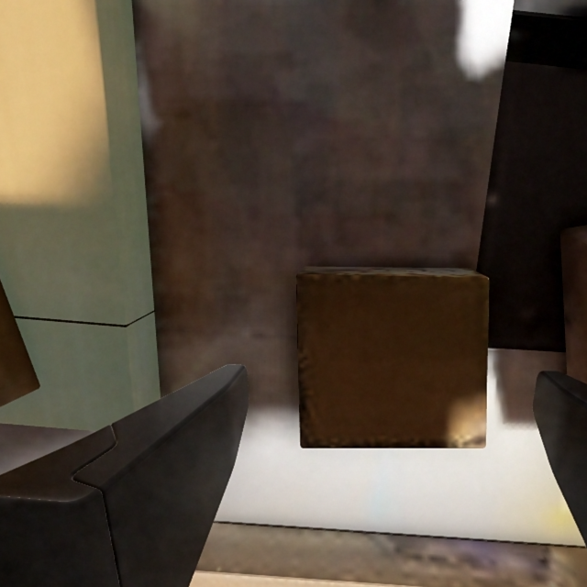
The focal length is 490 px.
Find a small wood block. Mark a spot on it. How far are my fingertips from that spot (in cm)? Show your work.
Where the fingertips would meet: at (390, 390), depth ≈ 10.9 cm
Small wood block: at (415, 370), depth ≈ 11.5 cm
Forward = object depth − fingertip depth = 11.5 − 10.9 = 0.6 cm
Right of the fingertips ≈ 0.6 cm
Down from the fingertips ≈ -0.3 cm
Total distance = √(forward² + right² + down²) = √(0.6² + 0.6² + (-0.3)²) = 0.9 cm
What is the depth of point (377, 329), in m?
0.11
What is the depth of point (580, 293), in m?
0.12
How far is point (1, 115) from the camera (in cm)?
9.8
